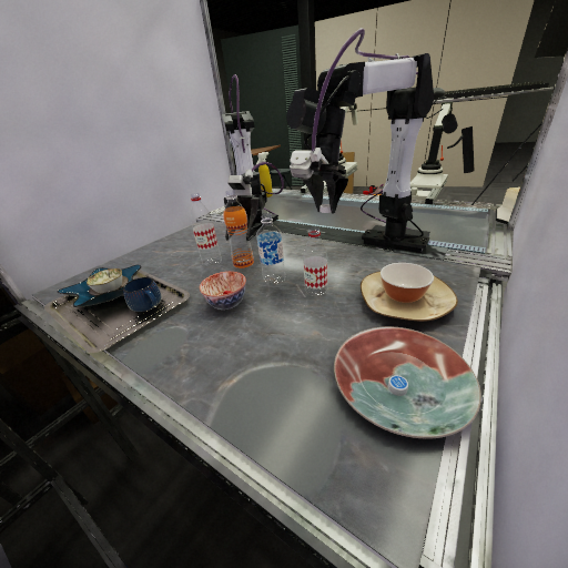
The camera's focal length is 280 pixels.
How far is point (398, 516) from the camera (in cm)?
32.4
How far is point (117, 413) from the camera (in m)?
1.20
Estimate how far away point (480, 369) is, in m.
0.56
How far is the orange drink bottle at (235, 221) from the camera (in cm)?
76.7
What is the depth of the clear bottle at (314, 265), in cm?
68.8
